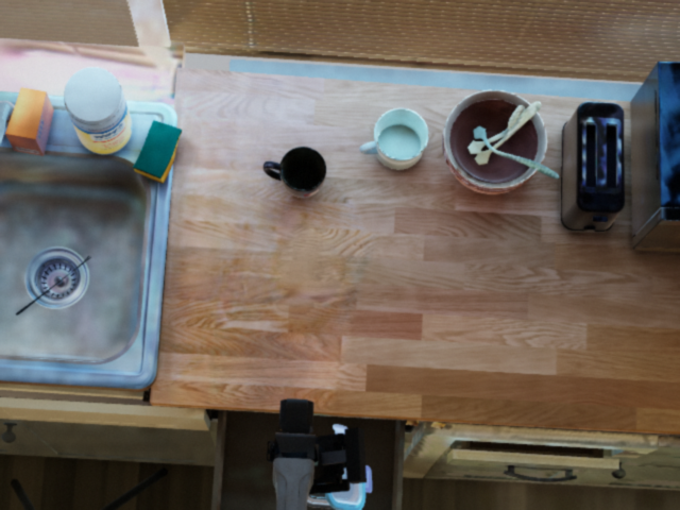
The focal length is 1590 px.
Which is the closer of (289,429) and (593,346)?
(289,429)

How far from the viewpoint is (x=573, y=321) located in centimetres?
295.6

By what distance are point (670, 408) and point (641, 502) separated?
93.0 cm

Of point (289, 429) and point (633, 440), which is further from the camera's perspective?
point (633, 440)

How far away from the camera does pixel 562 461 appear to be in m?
2.974

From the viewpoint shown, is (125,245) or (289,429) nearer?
(289,429)

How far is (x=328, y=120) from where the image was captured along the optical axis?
3.028 meters

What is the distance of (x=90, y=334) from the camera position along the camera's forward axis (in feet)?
10.197

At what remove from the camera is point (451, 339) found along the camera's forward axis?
294.2 cm

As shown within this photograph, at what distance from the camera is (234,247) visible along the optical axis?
2.968m

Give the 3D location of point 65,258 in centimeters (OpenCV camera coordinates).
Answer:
(-54.4, 0.7, 314.9)

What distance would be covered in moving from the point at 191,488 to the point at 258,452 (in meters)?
0.743

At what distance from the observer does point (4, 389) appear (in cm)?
291.4

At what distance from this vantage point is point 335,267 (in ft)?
9.729

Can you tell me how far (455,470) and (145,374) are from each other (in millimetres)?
924

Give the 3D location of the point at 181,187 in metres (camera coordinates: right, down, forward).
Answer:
(-0.299, -0.127, 2.990)

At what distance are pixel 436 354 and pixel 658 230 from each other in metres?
0.463
